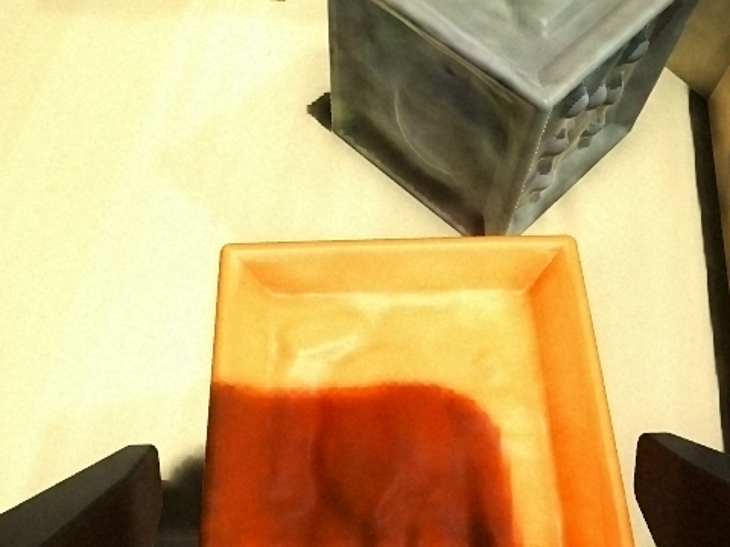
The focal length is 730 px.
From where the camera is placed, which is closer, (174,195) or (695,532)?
(695,532)

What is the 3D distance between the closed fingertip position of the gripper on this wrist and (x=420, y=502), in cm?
1.5

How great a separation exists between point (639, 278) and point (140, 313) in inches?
4.43

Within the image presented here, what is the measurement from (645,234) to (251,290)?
106 mm

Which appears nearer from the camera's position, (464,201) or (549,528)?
(549,528)

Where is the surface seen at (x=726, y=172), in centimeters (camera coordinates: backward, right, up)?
(-17.6, 8.5, 2.4)

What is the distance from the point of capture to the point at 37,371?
155 millimetres

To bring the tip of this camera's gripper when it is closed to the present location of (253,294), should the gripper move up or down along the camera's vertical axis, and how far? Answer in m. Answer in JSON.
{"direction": "up", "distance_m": 0.027}

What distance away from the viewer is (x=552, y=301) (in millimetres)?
107

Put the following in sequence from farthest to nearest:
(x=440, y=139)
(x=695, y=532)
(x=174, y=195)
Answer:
(x=174, y=195) → (x=440, y=139) → (x=695, y=532)

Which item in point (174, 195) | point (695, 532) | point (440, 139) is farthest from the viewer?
point (174, 195)

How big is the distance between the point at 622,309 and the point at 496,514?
0.084 metres

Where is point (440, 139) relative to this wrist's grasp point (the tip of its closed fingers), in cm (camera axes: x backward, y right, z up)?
(-4.6, 1.1, 5.8)

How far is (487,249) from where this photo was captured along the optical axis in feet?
0.359

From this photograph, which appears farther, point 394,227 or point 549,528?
point 394,227

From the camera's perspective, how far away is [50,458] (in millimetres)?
146

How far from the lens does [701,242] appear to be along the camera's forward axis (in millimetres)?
173

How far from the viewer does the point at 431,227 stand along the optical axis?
0.174 meters

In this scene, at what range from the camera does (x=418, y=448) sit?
0.318 feet

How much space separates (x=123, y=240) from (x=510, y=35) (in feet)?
0.320

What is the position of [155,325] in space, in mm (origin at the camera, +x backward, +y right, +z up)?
(-160, -46, -12)

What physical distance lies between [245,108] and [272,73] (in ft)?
0.045

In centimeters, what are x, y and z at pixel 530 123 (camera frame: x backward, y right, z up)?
(-12.9, 2.9, 2.6)

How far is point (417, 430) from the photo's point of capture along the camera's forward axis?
3.86 inches

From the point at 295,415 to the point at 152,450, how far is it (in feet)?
0.071

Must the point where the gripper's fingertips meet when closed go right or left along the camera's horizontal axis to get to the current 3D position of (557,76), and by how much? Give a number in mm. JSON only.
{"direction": "right", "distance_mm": 28}

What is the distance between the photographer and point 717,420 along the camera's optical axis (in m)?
0.152
